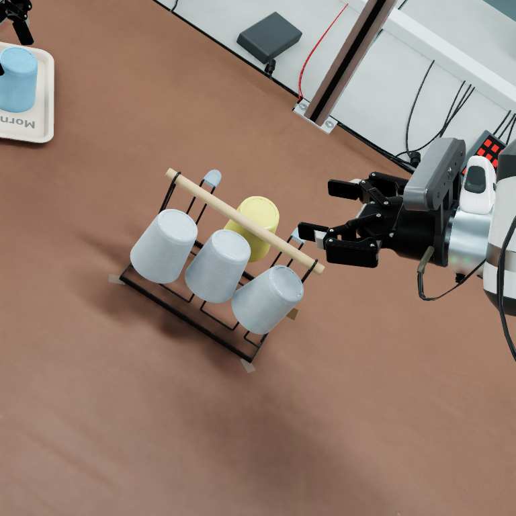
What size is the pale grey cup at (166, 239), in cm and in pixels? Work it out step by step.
Actual size ≈ 10.1 cm
Opposite edges: (147, 278), (181, 211)
Size in pixels = √((181 − 147)² + (278 − 211)²) = 75 px
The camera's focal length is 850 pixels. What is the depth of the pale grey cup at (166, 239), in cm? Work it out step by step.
Distance from the camera = focal length × actual size / size in pixels = 850 × 10.1 / 75 = 114.5 cm
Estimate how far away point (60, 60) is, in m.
1.46
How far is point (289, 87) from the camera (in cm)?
165.4
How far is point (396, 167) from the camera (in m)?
1.61
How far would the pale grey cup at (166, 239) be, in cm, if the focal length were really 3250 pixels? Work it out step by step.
Distance from the camera = focal length × actual size / size in pixels = 3250 × 10.1 / 75 = 437.7 cm
